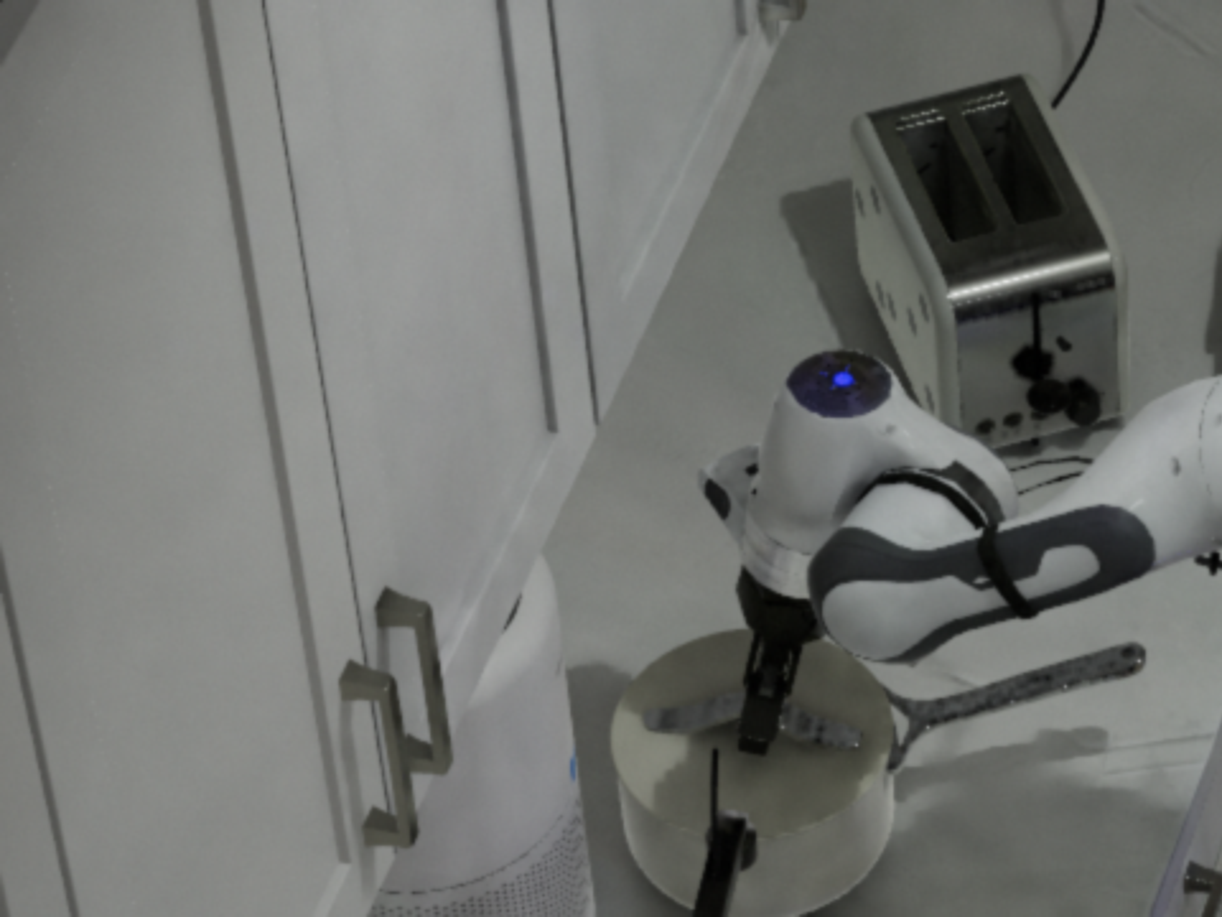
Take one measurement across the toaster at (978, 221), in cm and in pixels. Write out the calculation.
True size: about 27.7 cm
Opposite edges: (934, 96), (1053, 432)
Size in pixels = sqrt((1053 - 934)^2 + (432 - 96)^2) = 356 px
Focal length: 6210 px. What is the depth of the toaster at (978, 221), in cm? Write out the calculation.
Depth = focal length * true size / size in pixels = 6210 * 27.7 / 356 = 483.2 cm
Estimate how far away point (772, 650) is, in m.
4.318
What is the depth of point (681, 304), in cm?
492.0
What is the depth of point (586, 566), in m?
4.722
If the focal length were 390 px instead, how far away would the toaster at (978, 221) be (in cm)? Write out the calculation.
Depth = focal length * true size / size in pixels = 390 * 27.7 / 356 = 30.3 cm
